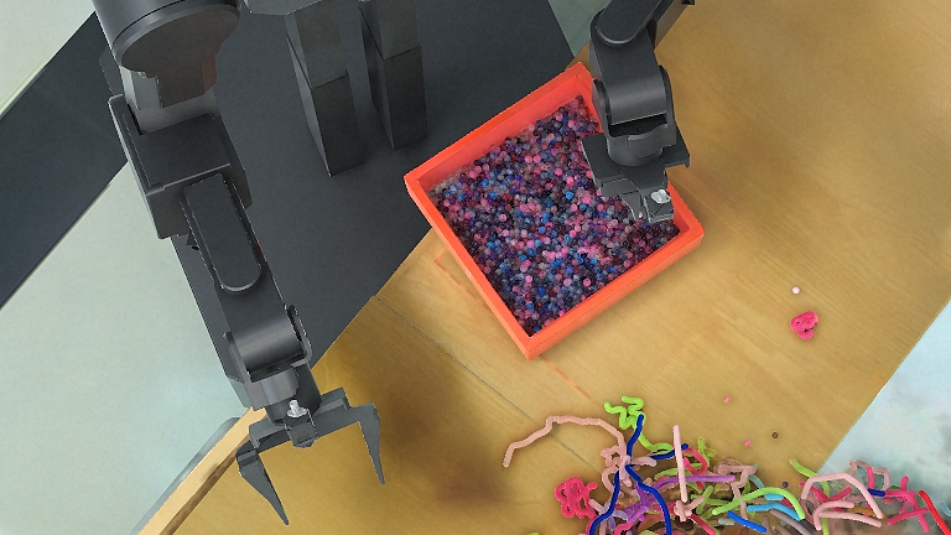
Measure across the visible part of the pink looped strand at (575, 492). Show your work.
True size ≈ 4.2 cm
Edges: (574, 516), (576, 476)
Size in the image = √((576 - 574)² + (516 - 476)²) = 40 px
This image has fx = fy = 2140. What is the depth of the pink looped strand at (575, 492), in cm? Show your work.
Distance from the camera = focal length · true size / size in the image = 2140 · 4.2 / 40 = 224.7 cm
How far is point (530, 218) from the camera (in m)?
2.356
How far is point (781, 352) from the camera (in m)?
2.356
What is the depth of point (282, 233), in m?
2.891
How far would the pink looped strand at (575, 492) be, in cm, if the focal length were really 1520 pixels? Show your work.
Distance from the camera = focal length · true size / size in the image = 1520 · 4.2 / 40 = 159.6 cm
